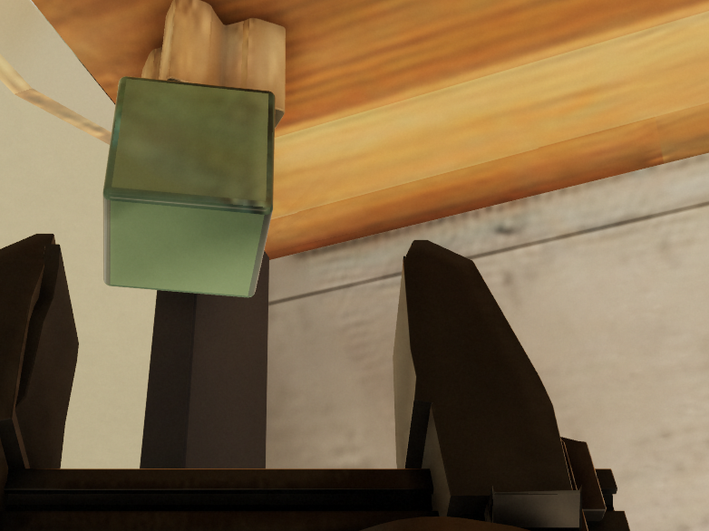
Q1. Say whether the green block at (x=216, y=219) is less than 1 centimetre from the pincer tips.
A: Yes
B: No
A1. B

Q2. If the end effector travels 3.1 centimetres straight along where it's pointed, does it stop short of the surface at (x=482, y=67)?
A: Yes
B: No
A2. A

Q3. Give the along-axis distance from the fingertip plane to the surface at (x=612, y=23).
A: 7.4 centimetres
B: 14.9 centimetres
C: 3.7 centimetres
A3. A

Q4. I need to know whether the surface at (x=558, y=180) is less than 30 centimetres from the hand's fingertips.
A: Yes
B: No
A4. A

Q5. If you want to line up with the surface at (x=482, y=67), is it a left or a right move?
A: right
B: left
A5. A

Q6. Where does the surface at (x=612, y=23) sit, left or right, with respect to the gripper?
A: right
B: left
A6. A

